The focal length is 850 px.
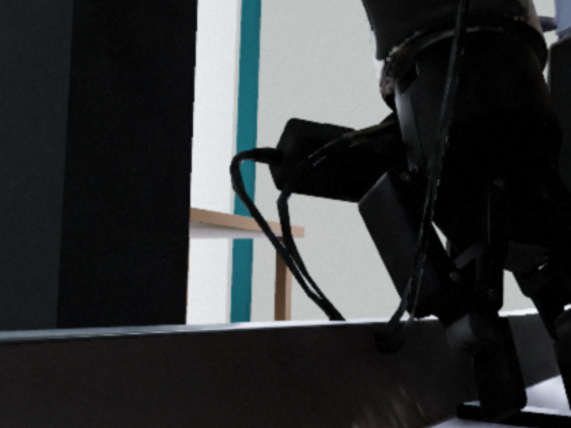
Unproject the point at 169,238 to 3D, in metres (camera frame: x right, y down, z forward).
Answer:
(-0.071, 0.015, 0.537)

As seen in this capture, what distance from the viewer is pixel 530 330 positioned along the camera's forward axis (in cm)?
57.1

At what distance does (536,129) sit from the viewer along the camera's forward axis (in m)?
0.381

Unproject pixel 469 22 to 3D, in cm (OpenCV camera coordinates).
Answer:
(8.8, -9.1, 39.7)

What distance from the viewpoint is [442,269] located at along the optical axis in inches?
13.21

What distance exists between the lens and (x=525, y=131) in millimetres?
381

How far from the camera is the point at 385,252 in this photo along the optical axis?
0.357 metres

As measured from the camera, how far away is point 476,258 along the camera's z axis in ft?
1.156

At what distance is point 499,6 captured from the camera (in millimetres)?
394

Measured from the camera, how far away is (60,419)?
0.182m
